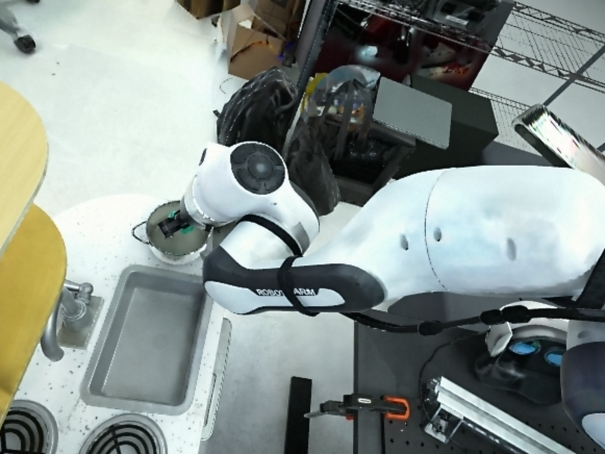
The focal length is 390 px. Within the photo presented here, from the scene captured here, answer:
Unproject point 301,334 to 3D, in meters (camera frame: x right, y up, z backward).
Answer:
(-0.007, -0.371, -1.404)

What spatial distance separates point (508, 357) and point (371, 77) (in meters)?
0.96

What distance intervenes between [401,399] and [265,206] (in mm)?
392

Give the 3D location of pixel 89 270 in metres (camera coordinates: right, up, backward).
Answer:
(-0.414, -0.079, -0.746)

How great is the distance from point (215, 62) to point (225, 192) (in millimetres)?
1748

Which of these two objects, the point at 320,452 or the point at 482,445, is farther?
the point at 320,452

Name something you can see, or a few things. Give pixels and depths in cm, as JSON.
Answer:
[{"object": "black bag", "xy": [296, 158], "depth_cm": 133.2}]

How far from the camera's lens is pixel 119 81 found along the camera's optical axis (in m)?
1.72

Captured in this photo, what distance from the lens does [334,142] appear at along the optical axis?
1.49 metres

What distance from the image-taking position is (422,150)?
5.670 ft

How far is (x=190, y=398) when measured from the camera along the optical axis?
0.69 meters

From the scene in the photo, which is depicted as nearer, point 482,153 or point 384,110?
point 384,110

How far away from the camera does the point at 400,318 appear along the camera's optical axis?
73.7 cm

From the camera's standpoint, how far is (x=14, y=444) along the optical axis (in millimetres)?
592

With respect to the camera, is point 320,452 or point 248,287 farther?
point 320,452

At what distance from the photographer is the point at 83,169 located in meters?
1.46

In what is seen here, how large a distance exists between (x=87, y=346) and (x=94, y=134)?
45.14 inches

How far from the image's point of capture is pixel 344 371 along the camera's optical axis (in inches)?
54.65
